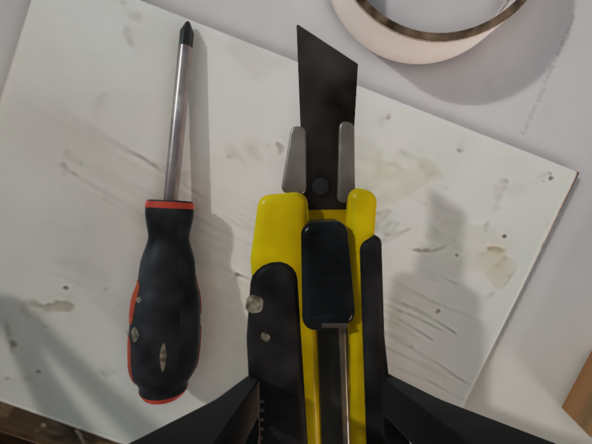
Pick the nearer of point (88, 276) and the white masking tape roll at (395, 42).

The white masking tape roll at (395, 42).

What depth does the camera see point (122, 273) at in inches? Round it.

About 6 in.

Could you work out the distance between the white masking tape roll at (395, 42) and point (108, 262) in inches? Round it.

About 6 in.

So how far away from us is point (185, 47) in this picture in inches? Round it.

About 5 in.

Need the closer of point (319, 156) and point (108, 262) to the camera.

Point (319, 156).

what is distance of point (59, 158) to the camera
Answer in inches. Round it.

About 6 in.

